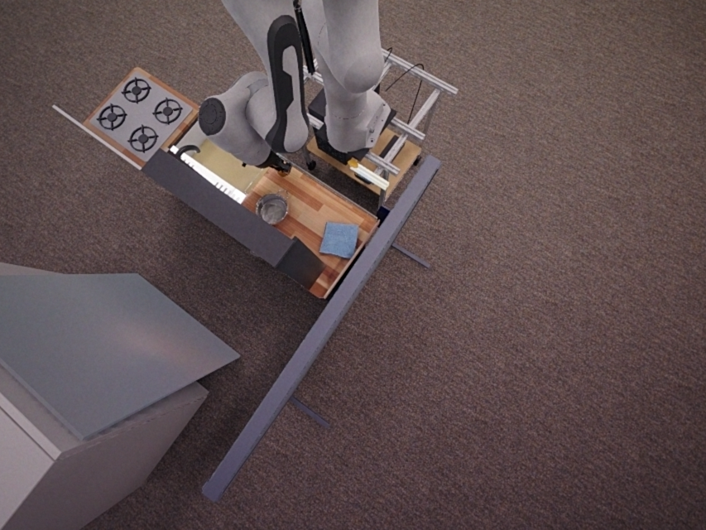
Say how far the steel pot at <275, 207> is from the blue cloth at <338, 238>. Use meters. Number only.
0.23

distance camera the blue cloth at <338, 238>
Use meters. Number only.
0.93

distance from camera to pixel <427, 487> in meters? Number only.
1.27

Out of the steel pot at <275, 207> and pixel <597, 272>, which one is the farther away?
pixel <597, 272>

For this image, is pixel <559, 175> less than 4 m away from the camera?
yes

